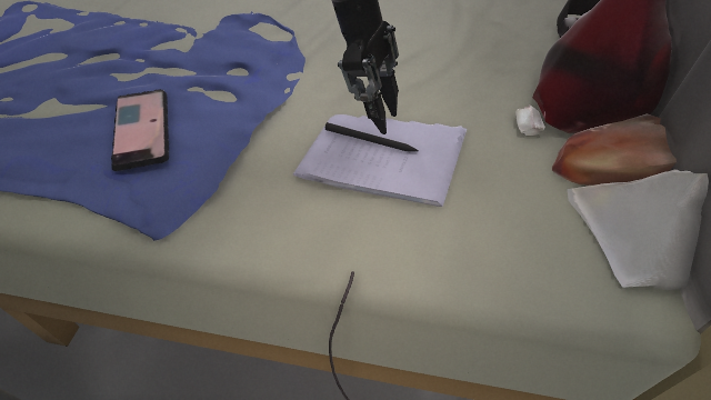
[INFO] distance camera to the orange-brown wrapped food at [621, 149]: 0.578 metres
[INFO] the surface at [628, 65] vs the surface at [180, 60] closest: The surface at [628, 65]
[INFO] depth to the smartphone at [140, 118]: 0.667 metres
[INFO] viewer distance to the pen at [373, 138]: 0.635 metres
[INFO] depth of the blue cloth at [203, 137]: 0.657 metres
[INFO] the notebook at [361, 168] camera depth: 0.609 metres
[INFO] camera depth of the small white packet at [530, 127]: 0.653 metres
